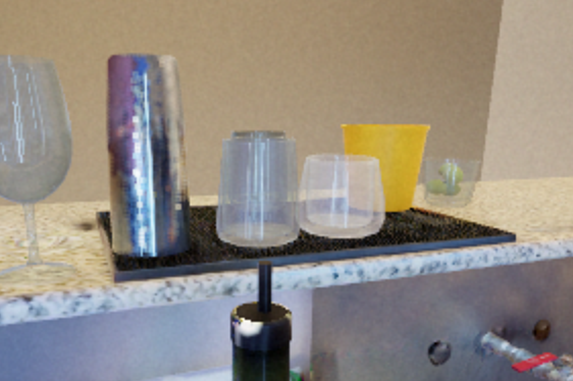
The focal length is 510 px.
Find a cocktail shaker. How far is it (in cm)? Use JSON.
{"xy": [147, 84], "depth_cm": 44.2}
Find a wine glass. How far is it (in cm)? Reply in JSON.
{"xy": [13, 153], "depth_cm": 39.5}
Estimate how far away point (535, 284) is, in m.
0.789
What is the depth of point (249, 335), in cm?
21.3
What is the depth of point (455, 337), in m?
0.761
